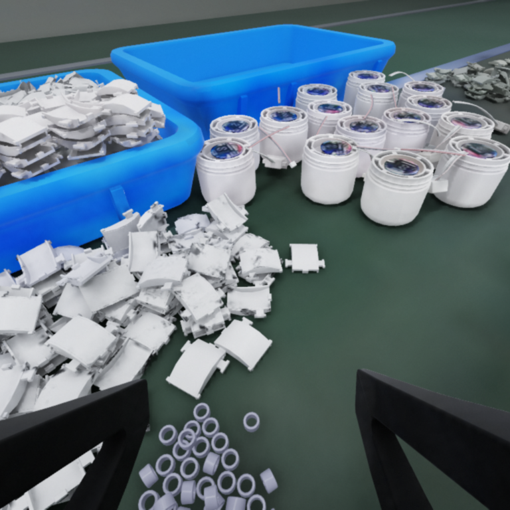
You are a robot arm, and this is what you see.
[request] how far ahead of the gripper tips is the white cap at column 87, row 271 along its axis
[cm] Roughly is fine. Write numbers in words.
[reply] Eleven centimetres.
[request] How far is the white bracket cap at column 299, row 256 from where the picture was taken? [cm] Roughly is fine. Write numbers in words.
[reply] Twenty-four centimetres.
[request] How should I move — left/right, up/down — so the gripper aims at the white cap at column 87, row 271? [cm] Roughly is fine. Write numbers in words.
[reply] Left: eleven centimetres, up: one centimetre.
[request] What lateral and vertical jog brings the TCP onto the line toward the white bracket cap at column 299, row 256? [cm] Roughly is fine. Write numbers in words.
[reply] Right: three centimetres, up: two centimetres.
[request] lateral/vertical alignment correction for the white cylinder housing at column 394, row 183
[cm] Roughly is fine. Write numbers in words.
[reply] Right: eleven centimetres, up: seven centimetres.
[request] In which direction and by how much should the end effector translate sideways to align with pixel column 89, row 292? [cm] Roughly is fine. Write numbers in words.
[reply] Left: eleven centimetres.
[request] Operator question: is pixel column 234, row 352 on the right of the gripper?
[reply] No.
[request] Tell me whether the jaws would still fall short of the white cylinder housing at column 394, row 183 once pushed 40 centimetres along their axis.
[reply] No.
